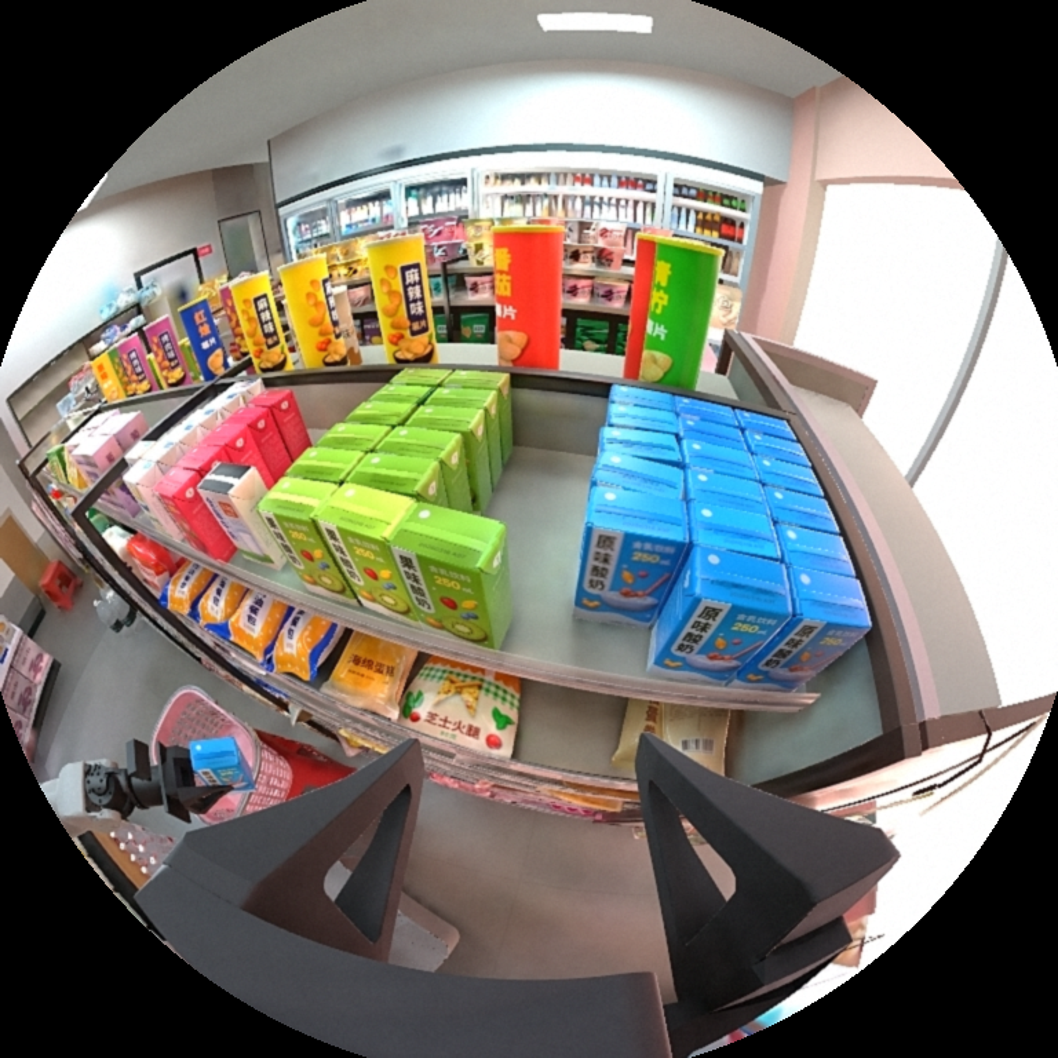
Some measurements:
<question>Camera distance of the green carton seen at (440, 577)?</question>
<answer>About 8.5 in</answer>
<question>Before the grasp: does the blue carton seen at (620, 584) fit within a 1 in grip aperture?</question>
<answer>No</answer>
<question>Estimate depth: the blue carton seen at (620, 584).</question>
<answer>About 10.0 in</answer>
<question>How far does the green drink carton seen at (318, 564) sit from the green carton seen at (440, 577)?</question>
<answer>About 4.8 in</answer>
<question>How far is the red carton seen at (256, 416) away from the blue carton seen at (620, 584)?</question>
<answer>About 16.6 in</answer>
